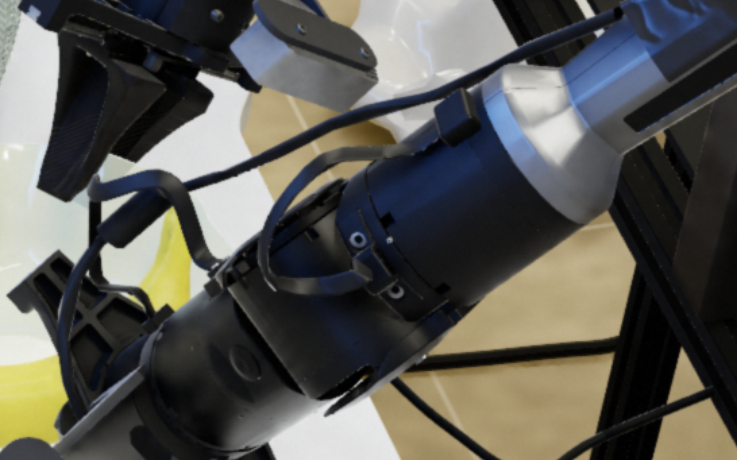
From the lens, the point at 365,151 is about 90 cm away.
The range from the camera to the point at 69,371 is 103 cm.
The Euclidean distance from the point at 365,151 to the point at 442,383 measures 151 cm.
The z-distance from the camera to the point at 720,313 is 139 cm.
